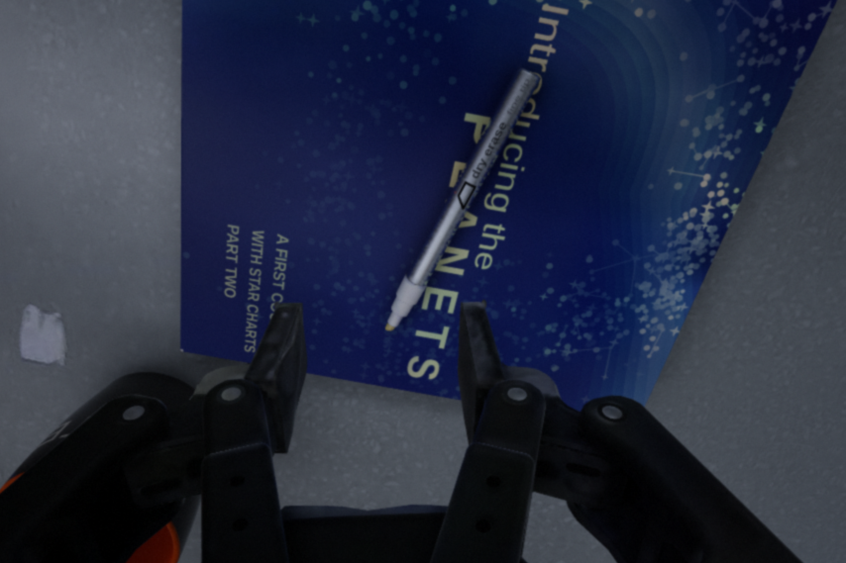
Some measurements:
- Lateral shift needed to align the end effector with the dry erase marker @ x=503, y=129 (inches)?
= right by 1.8
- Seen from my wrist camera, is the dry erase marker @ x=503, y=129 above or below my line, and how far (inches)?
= up by 1.6
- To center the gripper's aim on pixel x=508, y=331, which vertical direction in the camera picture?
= down
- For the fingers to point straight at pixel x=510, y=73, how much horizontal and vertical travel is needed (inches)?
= right by 1.9; up by 2.4
